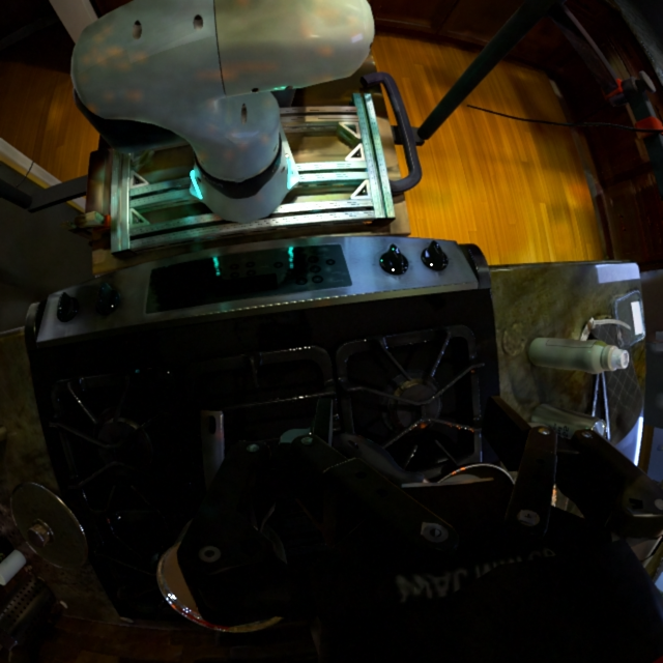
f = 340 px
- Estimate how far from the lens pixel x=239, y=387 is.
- 18.4 inches.
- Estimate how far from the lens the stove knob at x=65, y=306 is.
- 16.6 inches.
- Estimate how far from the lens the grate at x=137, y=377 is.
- 16.1 inches.
